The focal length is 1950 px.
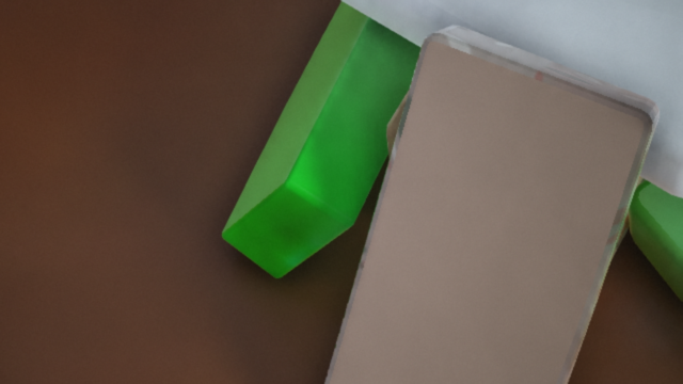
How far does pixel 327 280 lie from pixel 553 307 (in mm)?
81

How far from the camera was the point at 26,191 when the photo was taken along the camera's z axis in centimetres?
50.9

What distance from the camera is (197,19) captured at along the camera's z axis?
0.529 metres

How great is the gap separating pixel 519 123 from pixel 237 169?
0.111m

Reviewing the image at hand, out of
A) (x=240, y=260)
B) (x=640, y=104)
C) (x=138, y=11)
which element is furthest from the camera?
(x=138, y=11)

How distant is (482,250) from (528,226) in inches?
0.49

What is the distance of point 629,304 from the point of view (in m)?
0.482

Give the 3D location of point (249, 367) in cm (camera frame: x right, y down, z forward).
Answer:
(-2.3, 4.3, 48.2)

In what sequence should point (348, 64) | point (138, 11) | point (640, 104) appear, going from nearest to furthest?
point (640, 104) → point (348, 64) → point (138, 11)

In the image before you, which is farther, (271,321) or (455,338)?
(271,321)

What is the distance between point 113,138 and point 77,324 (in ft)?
0.176

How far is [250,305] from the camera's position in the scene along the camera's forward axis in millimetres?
489

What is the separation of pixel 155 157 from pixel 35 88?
0.132 feet

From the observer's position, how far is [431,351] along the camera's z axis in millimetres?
442

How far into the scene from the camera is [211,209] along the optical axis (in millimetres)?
503

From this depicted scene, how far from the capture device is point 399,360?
0.446 m

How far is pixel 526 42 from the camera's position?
44.1cm

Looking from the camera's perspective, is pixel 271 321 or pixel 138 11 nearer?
pixel 271 321

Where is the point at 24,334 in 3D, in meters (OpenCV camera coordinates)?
(-0.080, 0.036, 0.490)

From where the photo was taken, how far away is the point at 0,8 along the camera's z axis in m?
0.536

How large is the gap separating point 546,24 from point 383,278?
0.069m

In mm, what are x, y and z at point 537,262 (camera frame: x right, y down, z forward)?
(43, 15, 425)

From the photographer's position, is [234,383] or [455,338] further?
[234,383]
